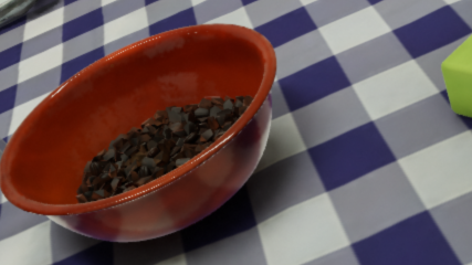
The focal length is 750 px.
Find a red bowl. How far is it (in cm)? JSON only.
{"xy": [202, 53], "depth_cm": 46.4}
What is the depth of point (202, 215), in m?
0.390
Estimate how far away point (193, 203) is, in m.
0.374
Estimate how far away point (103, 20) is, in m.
0.676
